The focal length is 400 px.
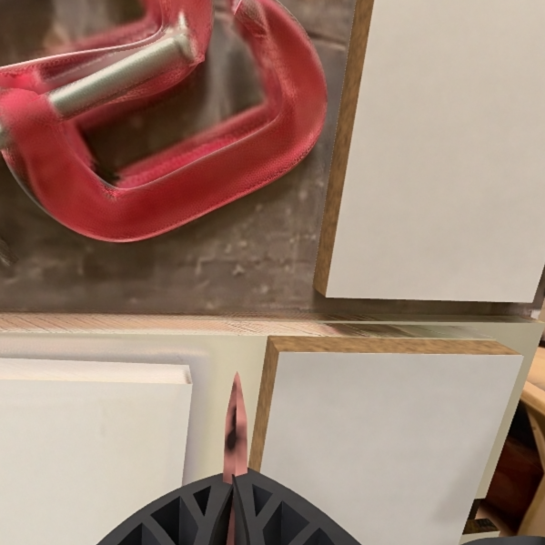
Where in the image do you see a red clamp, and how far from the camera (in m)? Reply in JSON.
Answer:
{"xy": [105, 216], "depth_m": 0.147}

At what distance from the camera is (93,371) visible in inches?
5.70

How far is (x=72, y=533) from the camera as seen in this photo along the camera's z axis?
0.15 metres

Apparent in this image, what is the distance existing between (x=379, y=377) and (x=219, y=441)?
0.08 m

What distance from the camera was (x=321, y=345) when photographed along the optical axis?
0.17 m

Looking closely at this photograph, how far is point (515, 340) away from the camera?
0.784 feet

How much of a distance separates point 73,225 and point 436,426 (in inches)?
7.24

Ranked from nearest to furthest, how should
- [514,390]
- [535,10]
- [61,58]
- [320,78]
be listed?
[61,58]
[320,78]
[535,10]
[514,390]

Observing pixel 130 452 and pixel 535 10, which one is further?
pixel 535 10

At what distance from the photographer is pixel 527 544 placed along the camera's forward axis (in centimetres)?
15.2

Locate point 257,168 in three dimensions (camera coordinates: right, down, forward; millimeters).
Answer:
(-6, -41, 161)

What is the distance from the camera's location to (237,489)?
0.292 feet

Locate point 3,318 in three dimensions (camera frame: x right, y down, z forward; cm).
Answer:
(-10.8, 1.9, 15.0)

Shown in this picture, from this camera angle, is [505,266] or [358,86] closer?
[358,86]

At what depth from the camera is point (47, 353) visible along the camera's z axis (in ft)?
0.48

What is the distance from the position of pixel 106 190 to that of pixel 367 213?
0.11m

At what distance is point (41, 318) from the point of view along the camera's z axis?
156 millimetres

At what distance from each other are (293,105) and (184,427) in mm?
135
